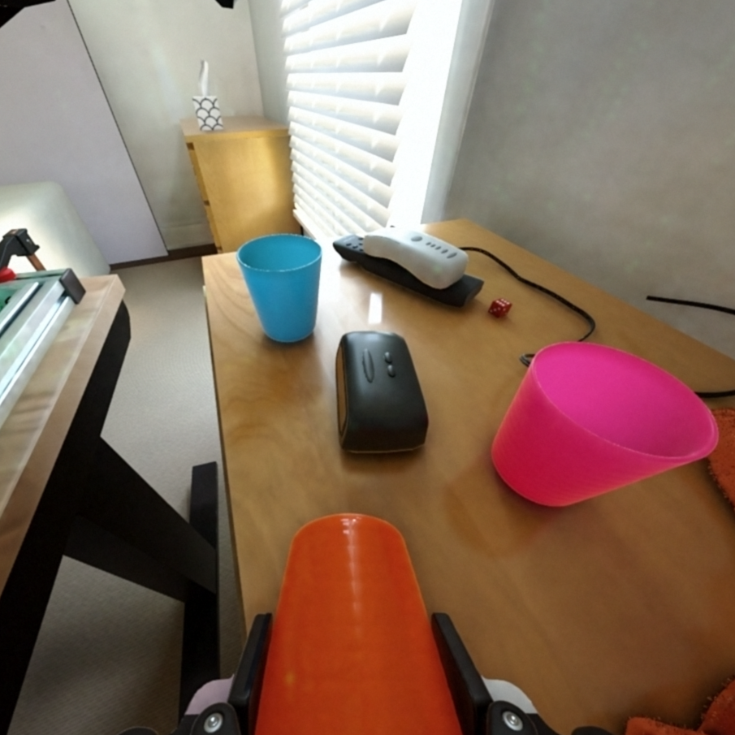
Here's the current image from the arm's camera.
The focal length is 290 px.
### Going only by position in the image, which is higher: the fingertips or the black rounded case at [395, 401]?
In the image, the black rounded case at [395, 401] appears higher than the fingertips.

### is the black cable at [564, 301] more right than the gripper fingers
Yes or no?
yes

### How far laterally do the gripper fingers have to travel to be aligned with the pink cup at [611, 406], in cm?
The lateral move that lines the hand up with the pink cup at [611, 406] is 16.3 centimetres to the right.

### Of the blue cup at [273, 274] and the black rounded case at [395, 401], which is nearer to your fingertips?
Of the blue cup at [273, 274] and the black rounded case at [395, 401], the one with less distance to the fingertips is the black rounded case.

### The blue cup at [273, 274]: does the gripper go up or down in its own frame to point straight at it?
For pointing at the blue cup at [273, 274], the required vertical shift in gripper coordinates is up.

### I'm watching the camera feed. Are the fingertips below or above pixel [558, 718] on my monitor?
The fingertips appear above pixel [558, 718] in the photo.

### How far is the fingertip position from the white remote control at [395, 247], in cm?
The Euclidean distance from the gripper fingertips to the white remote control is 34.1 centimetres.

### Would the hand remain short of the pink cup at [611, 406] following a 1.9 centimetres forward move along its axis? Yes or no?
yes

